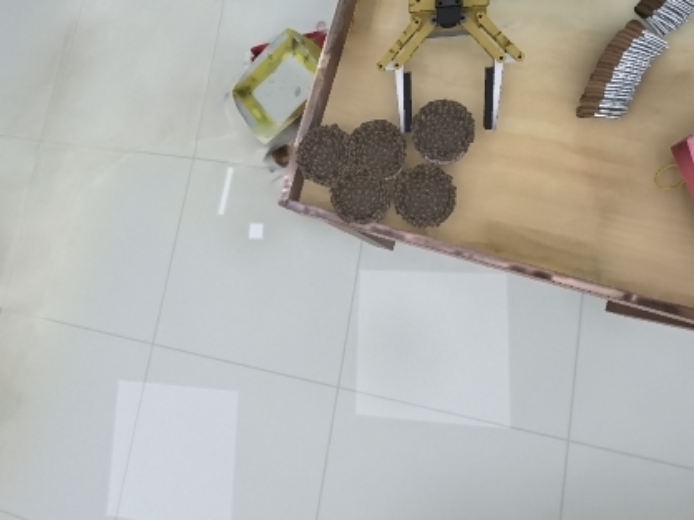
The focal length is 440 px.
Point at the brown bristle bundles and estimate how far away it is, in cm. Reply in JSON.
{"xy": [372, 203], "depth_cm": 51.4}
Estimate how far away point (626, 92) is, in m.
0.51
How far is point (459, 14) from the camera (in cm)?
43.2
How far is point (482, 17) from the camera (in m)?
0.46
